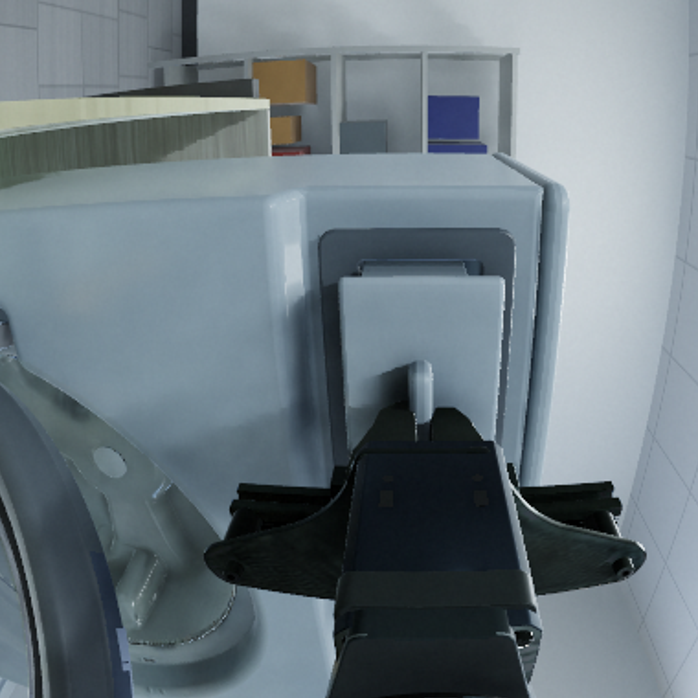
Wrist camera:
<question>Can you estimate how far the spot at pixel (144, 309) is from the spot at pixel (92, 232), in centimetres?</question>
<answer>I'd say 3 centimetres.</answer>
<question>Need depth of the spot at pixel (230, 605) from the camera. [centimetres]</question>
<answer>30 centimetres, roughly.</answer>
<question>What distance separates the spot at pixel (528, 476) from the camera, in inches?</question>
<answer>Approximately 9 inches.</answer>
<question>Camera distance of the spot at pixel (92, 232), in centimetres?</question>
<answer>Around 18 centimetres.</answer>
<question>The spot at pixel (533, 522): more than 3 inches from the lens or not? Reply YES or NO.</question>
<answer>YES</answer>
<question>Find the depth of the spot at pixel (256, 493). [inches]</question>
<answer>Close to 6 inches.</answer>
